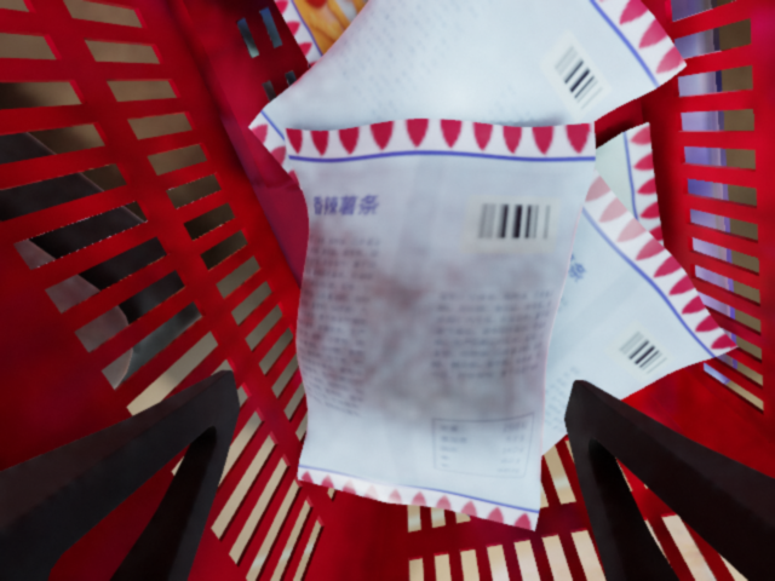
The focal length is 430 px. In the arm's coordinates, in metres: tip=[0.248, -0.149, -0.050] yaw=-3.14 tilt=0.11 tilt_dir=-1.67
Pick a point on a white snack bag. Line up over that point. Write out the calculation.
White snack bag: at (452, 287)
Going straight down, the gripper lands at: (400, 349)
Offset right in the image ≈ 0.015 m
Offset up in the image ≈ 0.020 m
Image right, in the arm's axes = (cos(yaw), sin(yaw)) = (cos(-3.14), sin(-3.14)) = (-1.000, -0.002)
Image up, in the arm's axes = (-sin(yaw), cos(yaw)) = (0.002, -1.000)
Move = offset right × image right + offset up × image up = 0.015 × (-1.000, -0.002) + 0.020 × (0.002, -1.000) = (-0.015, -0.020) m
Goal = tip + move = (0.248, -0.149) + (-0.015, -0.020) = (0.233, -0.169) m
Distance to move = √((-0.015)² + (-0.020)²) = 0.025 m
Lined up already (within 0.02 m)? 0.025 ≥ 0.02, so no
